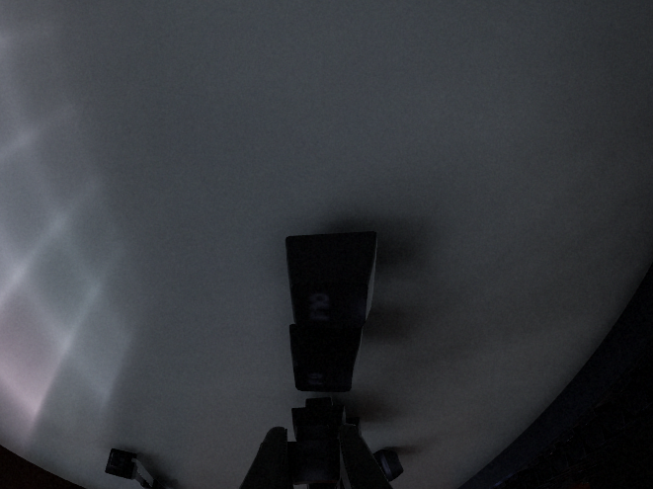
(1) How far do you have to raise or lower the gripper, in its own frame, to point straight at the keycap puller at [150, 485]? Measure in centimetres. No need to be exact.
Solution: down 15
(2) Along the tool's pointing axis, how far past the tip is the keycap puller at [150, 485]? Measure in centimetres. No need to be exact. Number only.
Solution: 5
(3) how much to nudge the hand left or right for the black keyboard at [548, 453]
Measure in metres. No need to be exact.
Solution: right 0.13
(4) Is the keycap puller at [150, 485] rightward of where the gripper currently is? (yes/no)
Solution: No
